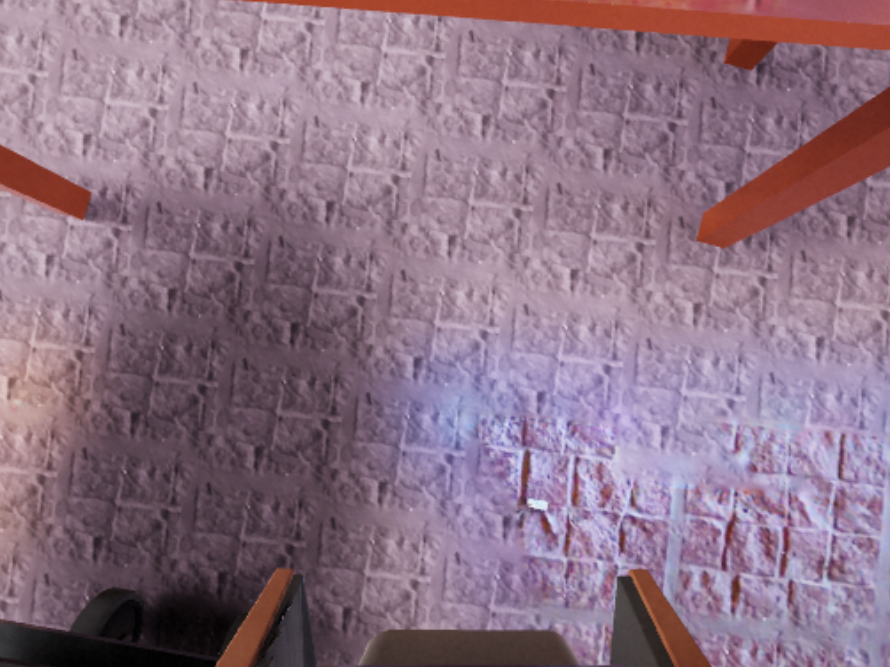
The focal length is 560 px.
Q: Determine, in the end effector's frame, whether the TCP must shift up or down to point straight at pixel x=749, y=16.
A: Move up.
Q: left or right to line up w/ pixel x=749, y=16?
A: Pretty sure it's right.
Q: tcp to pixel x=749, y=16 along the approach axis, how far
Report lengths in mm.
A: That'd be 250 millimeters.
